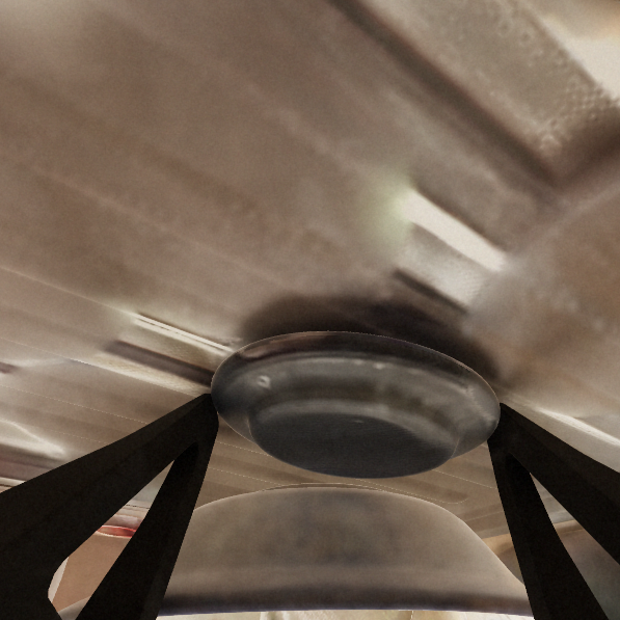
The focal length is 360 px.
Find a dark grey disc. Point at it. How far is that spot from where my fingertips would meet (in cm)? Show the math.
Where the fingertips would meet: pixel (352, 413), depth: about 11.6 cm
Dark grey disc: pixel (415, 394), depth: about 9.0 cm
Forward = object depth - fingertip depth = 9.0 - 11.6 = -2.6 cm
Right of the fingertips: about 1.6 cm
Down from the fingertips: about -1.3 cm
Total distance = sqrt(forward^2 + right^2 + down^2) = sqrt((-2.6)^2 + 1.6^2 + (-1.3)^2) = 3.3 cm
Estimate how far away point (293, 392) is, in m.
0.090
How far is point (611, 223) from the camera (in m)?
0.069
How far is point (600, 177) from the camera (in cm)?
6.3
